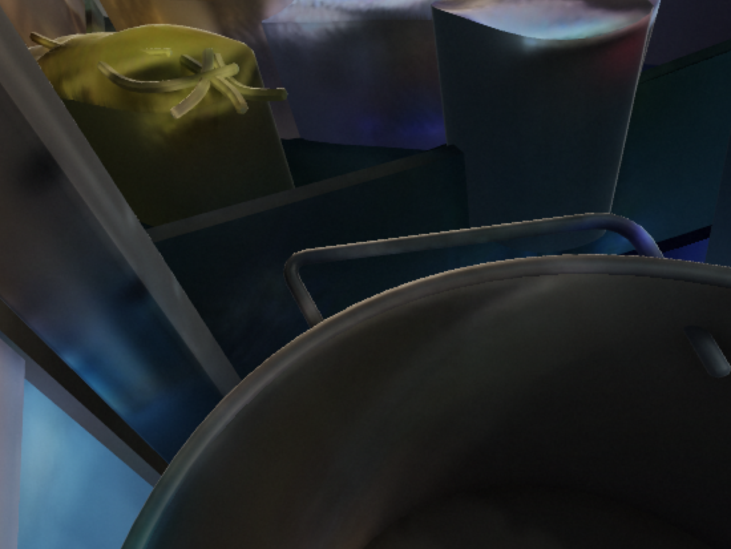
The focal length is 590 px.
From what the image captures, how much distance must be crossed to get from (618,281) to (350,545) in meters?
0.163

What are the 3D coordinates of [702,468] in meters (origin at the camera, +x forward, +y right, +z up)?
(0.223, 0.110, -0.065)

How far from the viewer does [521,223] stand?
0.623 ft

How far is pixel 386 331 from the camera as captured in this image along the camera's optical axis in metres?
0.175

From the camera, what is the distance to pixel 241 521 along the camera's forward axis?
17.6 cm

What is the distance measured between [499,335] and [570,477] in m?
0.110

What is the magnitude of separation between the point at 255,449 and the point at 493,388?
0.088 m

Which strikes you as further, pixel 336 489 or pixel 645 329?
pixel 336 489

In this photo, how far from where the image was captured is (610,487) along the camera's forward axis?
26.3 cm

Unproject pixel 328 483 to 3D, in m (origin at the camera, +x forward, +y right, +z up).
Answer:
(0.215, -0.015, -0.075)

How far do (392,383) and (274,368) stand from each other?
0.050m

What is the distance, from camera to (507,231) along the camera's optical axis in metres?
0.190

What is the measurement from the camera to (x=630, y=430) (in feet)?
0.734

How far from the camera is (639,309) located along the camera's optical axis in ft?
0.572

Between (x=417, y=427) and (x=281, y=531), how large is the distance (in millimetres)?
61

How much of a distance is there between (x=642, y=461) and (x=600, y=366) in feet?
0.203

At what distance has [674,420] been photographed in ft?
0.688

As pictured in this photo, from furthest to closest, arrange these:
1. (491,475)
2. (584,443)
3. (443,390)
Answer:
(491,475), (584,443), (443,390)

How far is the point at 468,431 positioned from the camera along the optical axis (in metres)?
0.237

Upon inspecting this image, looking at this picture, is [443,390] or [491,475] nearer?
[443,390]

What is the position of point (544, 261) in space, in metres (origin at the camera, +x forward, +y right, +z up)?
(0.169, 0.046, 0.003)

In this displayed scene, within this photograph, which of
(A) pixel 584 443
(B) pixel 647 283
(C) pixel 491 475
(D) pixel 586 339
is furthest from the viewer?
(C) pixel 491 475

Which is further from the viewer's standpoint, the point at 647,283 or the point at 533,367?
the point at 533,367
